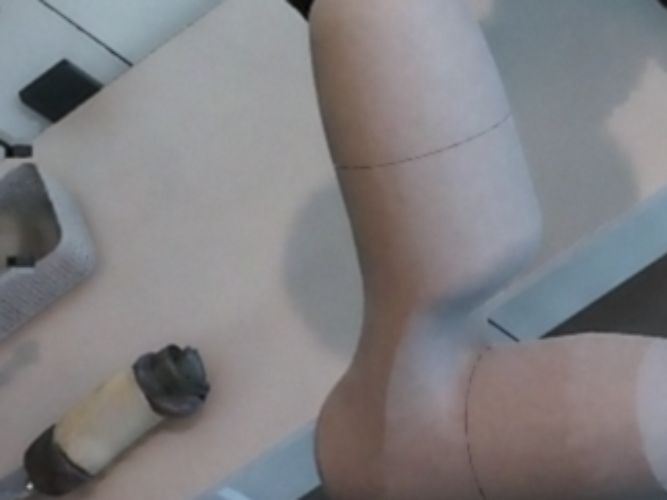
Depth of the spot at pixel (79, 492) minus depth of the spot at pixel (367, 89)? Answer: about 0.71m
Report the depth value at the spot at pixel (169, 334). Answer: about 2.50m
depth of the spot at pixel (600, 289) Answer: about 3.18m
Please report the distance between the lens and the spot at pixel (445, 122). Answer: about 1.79m
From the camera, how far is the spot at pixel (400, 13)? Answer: about 1.78m
